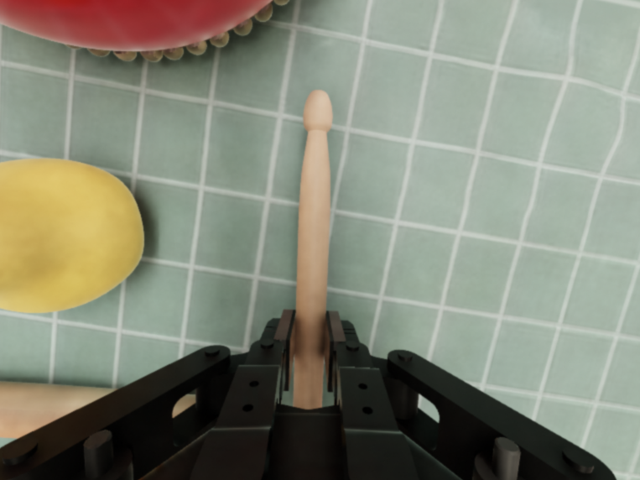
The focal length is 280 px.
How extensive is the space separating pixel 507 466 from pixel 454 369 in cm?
13.6

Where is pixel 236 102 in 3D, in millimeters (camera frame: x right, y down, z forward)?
(-47, -78, 160)

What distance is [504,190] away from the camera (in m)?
0.171

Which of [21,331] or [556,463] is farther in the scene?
[21,331]

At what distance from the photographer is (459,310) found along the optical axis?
181 mm

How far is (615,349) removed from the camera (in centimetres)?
18.6

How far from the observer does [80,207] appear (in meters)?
0.119

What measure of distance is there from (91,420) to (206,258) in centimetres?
11.2

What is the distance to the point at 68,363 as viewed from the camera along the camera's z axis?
0.588ft

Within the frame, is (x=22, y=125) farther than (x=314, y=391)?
Yes

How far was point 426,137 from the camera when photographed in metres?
0.167

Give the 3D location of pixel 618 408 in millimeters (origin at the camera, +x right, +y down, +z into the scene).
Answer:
(202, 114, 191)

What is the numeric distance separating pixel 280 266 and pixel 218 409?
8.9 cm

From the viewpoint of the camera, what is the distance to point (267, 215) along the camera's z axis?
17.0 cm

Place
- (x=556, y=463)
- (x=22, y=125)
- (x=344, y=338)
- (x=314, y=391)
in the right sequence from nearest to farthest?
(x=556, y=463), (x=344, y=338), (x=314, y=391), (x=22, y=125)

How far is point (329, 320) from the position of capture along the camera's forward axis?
0.133m

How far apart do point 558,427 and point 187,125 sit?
1.011ft

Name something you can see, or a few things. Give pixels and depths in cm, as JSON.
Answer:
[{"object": "wooden drumstick", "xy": [314, 209], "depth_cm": 13.0}]
